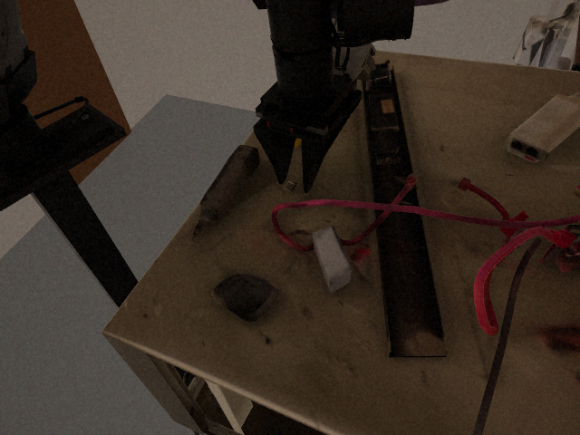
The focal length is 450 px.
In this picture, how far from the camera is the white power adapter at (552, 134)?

0.491 meters

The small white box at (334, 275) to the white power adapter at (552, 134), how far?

0.293 meters

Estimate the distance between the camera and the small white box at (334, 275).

0.414 meters

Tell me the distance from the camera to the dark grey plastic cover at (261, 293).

0.422 meters

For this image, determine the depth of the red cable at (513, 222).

0.396 meters

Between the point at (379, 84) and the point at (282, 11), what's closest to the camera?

the point at (282, 11)

